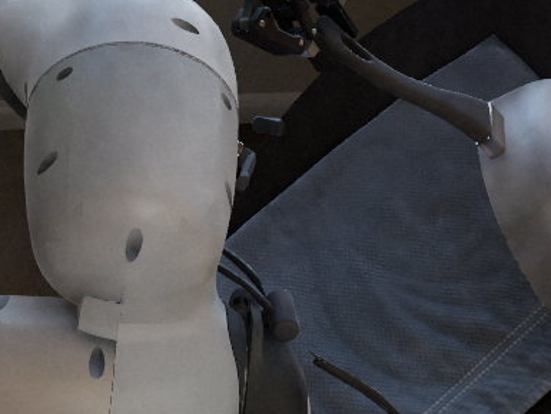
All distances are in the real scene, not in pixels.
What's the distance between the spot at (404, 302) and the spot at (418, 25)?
0.35 m
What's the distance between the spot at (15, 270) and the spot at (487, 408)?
1.14 m
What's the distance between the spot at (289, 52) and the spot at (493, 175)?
0.22 m
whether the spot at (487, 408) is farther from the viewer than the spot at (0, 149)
Nope
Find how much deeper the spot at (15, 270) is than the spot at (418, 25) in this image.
0.71 m
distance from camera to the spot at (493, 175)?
1.17 m
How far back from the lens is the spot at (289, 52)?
1.07 m
